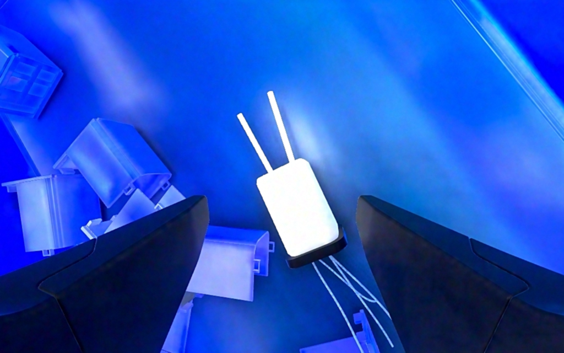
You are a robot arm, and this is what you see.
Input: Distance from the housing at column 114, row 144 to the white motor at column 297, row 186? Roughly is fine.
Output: 0.09m
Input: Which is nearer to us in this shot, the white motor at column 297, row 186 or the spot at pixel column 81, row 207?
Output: The white motor at column 297, row 186
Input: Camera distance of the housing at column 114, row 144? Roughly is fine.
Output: 0.12m
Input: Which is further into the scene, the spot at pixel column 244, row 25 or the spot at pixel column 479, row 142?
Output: The spot at pixel column 244, row 25
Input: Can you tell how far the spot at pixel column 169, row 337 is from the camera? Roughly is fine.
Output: 0.14m
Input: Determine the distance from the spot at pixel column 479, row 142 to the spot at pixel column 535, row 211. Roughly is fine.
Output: 0.04m
